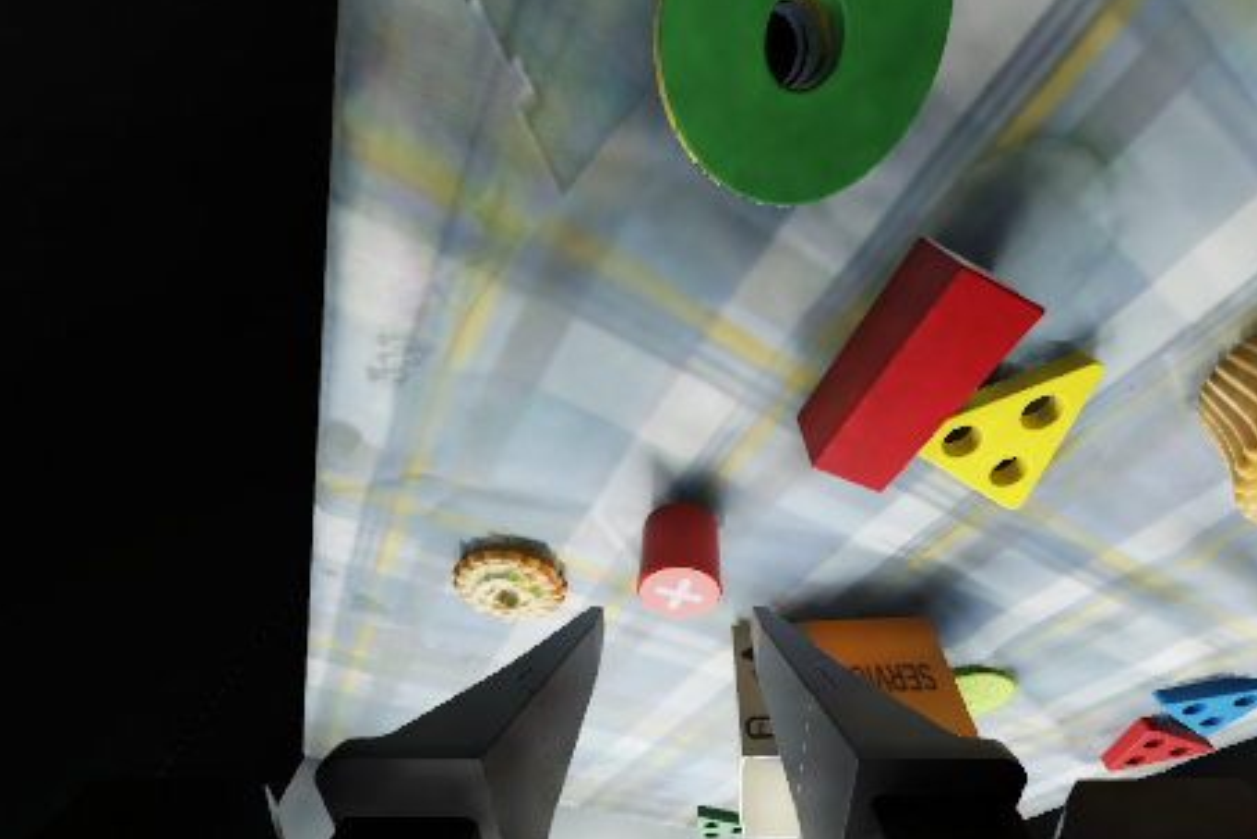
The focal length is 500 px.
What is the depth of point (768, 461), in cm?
16.7
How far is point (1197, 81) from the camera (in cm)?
10.4
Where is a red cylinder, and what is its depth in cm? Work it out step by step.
Position in the image: (668, 549)
Endpoints: (679, 501), (679, 617)
Apparent size = 617 − 501 = 116 px
Physical size ≈ 3.9 cm
Depth = focal length × physical size ÷ apparent size = 500 × 3.9 ÷ 116 = 16.8 cm
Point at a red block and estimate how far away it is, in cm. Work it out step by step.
Position in the image: (920, 308)
Endpoints: (841, 478), (985, 268)
Apparent size = √((985 − 841)² + (478 − 268)²) = 255 px
Physical size ≈ 5.8 cm
Depth = focal length × physical size ÷ apparent size = 500 × 5.8 ÷ 255 = 11.4 cm
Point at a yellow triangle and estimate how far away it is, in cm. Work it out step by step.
Position in the image: (1072, 375)
Endpoints: (966, 484), (1039, 366)
Apparent size = √((1039 − 966)² + (484 − 366)²) = 139 px
Physical size ≈ 4.0 cm
Depth = focal length × physical size ÷ apparent size = 500 × 4.0 ÷ 139 = 14.4 cm
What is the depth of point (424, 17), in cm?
9.8
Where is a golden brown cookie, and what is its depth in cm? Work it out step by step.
Position in the image: (532, 582)
Endpoints: (451, 582), (567, 582)
Apparent size = 567 − 451 = 116 px
Physical size ≈ 4.5 cm
Depth = focal length × physical size ÷ apparent size = 500 × 4.5 ÷ 116 = 19.4 cm
